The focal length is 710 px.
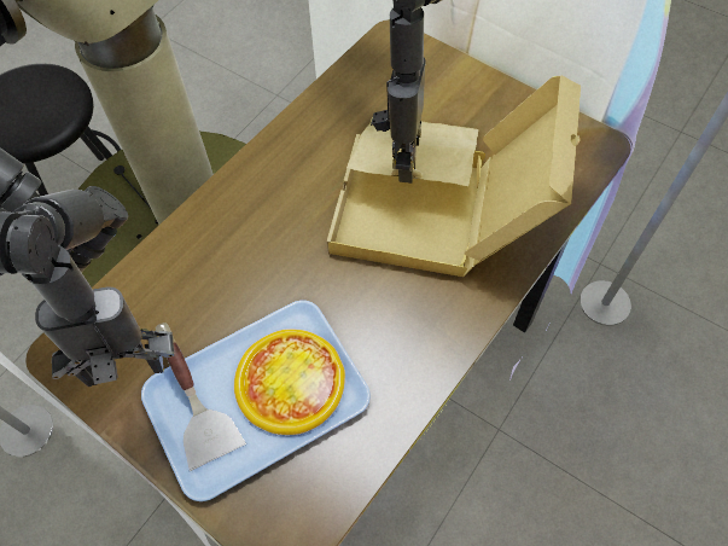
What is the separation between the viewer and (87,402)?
1.11 meters

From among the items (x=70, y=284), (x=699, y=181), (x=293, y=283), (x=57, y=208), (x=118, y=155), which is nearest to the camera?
(x=70, y=284)

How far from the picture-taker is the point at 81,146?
2.33 m

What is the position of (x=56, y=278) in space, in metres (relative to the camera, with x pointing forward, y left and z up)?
(0.707, 0.311, -0.006)

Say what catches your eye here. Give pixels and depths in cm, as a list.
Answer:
- silver spatula (198,442): 107.0 cm
- blue tray (213,390): 111.3 cm
- brown cardboard pizza box (545,179): 107.7 cm

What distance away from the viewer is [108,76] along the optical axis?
1.18 m

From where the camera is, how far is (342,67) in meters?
1.46

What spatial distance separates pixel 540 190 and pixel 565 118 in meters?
0.11

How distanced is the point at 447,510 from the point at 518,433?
0.27 m

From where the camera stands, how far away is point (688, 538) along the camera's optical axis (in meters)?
1.70

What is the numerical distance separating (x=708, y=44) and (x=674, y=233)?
839 millimetres

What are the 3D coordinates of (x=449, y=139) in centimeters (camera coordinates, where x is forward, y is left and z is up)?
(131.7, -15.9, 24.8)

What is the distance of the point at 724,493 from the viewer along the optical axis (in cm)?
174.6

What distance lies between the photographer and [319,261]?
4.039 ft

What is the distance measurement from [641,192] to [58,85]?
67.43 inches

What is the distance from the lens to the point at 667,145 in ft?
7.50

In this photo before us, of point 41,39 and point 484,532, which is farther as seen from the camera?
point 41,39

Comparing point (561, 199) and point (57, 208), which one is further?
point (561, 199)
